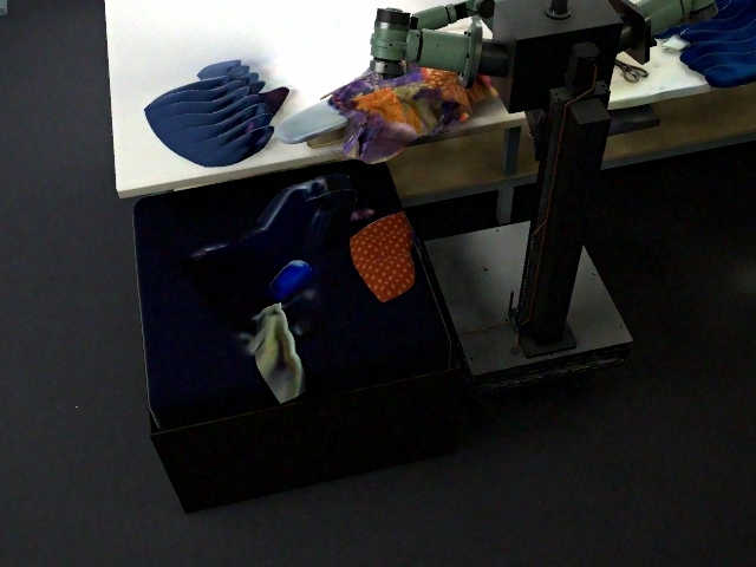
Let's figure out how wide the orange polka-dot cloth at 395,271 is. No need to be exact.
0.2 metres
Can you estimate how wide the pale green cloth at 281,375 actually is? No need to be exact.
0.1 metres
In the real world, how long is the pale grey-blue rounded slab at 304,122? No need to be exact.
0.2 metres
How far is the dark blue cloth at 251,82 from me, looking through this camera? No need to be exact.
2.9 metres
